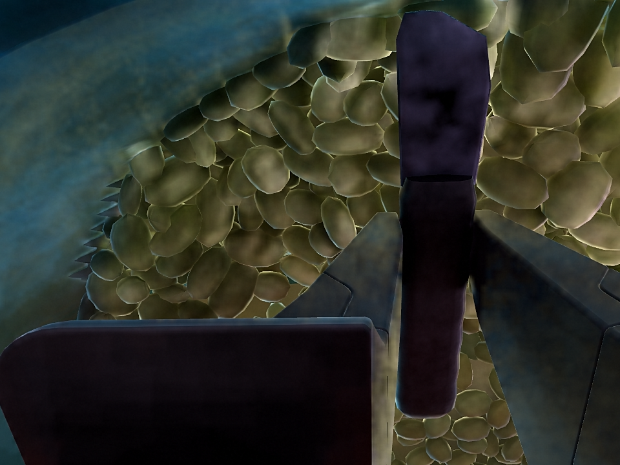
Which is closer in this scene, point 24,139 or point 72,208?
point 24,139

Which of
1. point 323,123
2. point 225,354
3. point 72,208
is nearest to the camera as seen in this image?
point 225,354

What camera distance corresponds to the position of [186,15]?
0.077 m

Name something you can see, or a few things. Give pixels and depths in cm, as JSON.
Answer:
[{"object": "small dark flat bar", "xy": [434, 124], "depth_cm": 9.6}]

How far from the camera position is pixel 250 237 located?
0.185 metres

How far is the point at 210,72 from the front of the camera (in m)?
0.116

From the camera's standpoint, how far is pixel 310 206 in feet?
0.538

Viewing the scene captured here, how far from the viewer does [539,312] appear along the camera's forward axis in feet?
0.251

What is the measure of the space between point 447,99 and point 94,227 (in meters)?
0.143

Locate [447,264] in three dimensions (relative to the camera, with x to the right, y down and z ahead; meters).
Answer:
(0.026, 0.006, 0.105)

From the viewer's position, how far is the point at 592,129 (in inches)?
4.54

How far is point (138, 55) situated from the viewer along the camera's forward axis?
0.291 ft

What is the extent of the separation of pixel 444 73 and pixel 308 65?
2.5cm

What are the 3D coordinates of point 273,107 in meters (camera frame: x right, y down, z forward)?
(-0.009, -0.032, 0.144)

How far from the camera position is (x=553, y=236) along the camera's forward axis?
143mm

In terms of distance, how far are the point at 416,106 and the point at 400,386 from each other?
0.063 meters

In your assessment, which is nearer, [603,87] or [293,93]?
[603,87]
